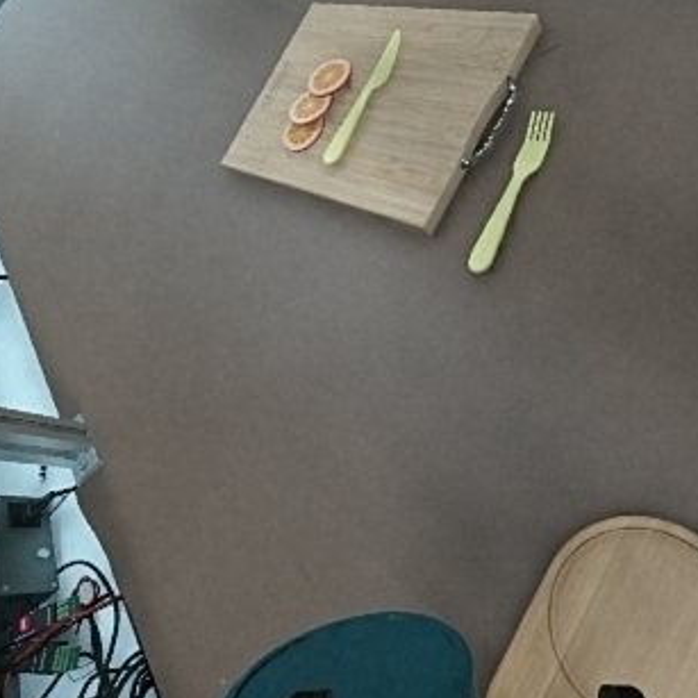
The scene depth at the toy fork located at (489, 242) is 0.443m.
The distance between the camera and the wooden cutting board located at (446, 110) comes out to 0.511m.
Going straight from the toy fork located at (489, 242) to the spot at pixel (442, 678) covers 0.370m.
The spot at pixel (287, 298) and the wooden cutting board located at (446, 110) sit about 0.250m from each other.
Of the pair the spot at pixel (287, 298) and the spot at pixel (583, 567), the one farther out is the spot at pixel (287, 298).
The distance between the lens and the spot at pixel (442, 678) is 0.140m.
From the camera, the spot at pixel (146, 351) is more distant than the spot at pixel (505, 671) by 0.373m.
